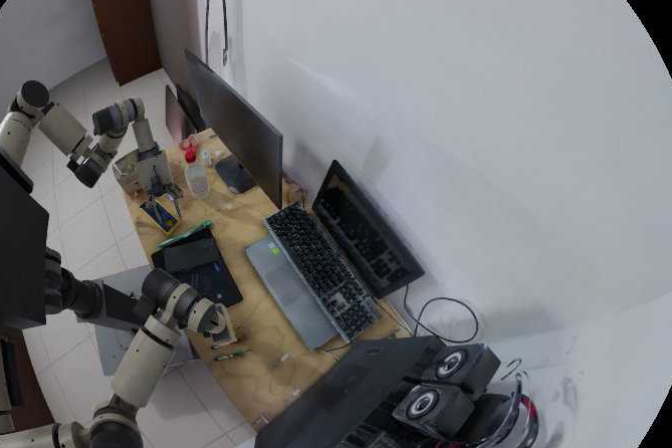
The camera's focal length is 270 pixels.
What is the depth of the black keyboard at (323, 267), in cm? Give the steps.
Physical size ≈ 13.2 cm
Edges: (304, 282), (340, 256)
Size in pixels = √((340 − 304)² + (282 − 256)²) = 44 px
Depth = focal length × physical size ÷ size in pixels = 270 × 13.2 ÷ 44 = 81.0 cm
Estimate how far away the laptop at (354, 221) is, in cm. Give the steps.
Physical size ≈ 36.3 cm
Edges: (324, 179), (402, 287)
Size in pixels = √((402 − 324)² + (287 − 179)²) = 133 px
Depth = focal length × physical size ÷ size in pixels = 270 × 36.3 ÷ 133 = 73.7 cm
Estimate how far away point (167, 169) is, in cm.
58.0
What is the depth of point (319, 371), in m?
0.679
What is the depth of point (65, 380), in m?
0.957
